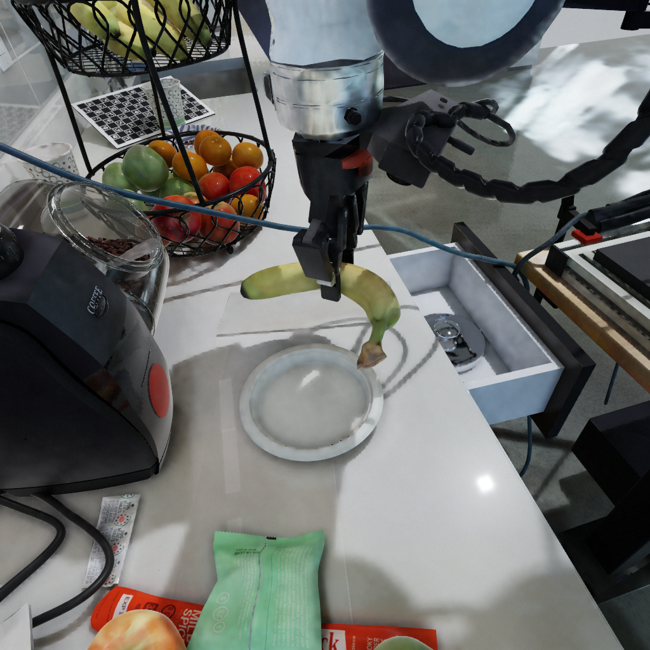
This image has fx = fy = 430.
Of the spot at pixel <68, 132> and the small white plate at <316, 396>, the shallower in depth is the small white plate at <316, 396>.
Of the banana at <364, 288> and the spot at pixel <216, 63>, the one farther from the camera is the spot at pixel <216, 63>.
In the real scene, the banana at <364, 288> and the spot at pixel <599, 483> are separated by 1034 mm, point to point.
In this image, the depth of the spot at pixel <279, 407> is roughly 462 mm.
The spot at pixel <599, 483> sits 1104 mm from the camera.
Taking the spot at pixel <105, 376> as the reference, the spot at pixel <361, 376> is farther away by 154 mm.
As far as I can tell, the spot at pixel <543, 518> is 363 mm from the camera.
